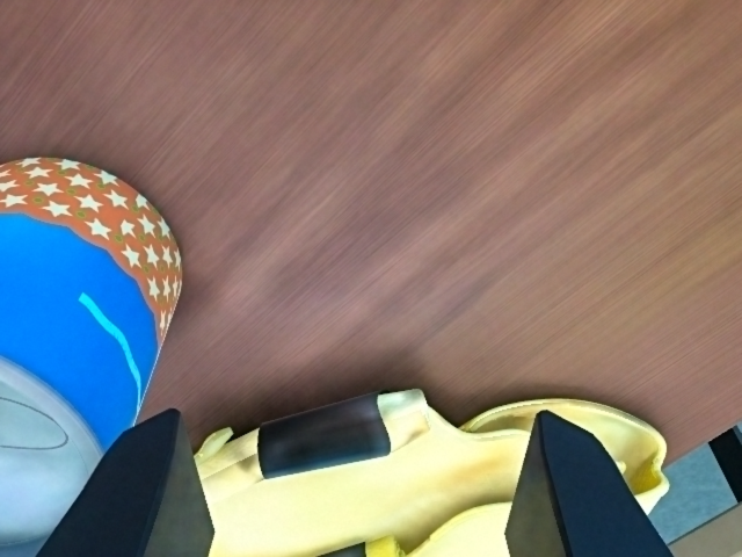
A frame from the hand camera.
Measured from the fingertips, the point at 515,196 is 10 cm away.
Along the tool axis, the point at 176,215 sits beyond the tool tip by 9 cm.
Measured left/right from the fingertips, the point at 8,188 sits 8 cm left.
